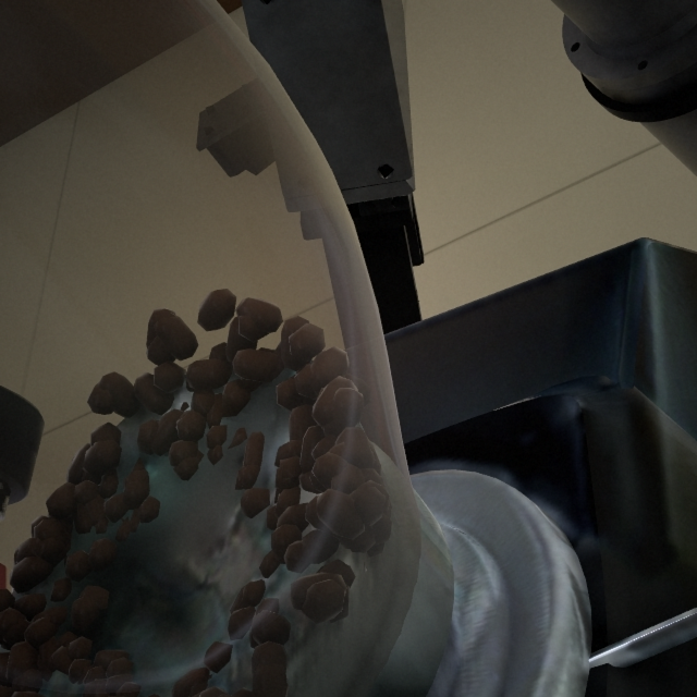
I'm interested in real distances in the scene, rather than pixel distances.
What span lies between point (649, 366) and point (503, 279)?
193.1cm

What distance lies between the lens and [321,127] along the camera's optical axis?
0.776m

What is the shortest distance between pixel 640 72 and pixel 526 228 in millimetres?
1207

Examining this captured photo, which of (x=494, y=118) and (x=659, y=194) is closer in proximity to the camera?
(x=659, y=194)

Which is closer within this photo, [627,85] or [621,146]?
[627,85]

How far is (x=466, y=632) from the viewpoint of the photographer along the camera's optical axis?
0.496 meters

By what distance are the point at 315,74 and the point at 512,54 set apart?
192.9 cm

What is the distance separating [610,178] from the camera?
244.2cm

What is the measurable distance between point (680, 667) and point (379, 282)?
368mm

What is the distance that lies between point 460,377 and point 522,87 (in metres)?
2.072

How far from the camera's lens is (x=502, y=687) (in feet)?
1.598

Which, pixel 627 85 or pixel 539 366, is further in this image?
pixel 627 85

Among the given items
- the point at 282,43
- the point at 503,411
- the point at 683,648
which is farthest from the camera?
the point at 282,43

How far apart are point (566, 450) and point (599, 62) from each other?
816 mm

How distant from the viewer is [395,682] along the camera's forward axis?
46.5cm

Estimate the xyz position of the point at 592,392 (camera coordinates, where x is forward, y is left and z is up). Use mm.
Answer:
(534, -55, -10)

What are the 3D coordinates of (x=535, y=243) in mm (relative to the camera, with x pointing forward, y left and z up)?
(2470, -194, 109)

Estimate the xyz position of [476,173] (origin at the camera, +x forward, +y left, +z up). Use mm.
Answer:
(2601, -140, 191)

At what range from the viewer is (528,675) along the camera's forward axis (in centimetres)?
48.4

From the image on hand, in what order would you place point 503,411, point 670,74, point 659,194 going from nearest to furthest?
point 503,411 < point 670,74 < point 659,194

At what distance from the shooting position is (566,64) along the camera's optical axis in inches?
102.05

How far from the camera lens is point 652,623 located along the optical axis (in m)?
0.491

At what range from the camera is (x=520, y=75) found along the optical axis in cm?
264.0
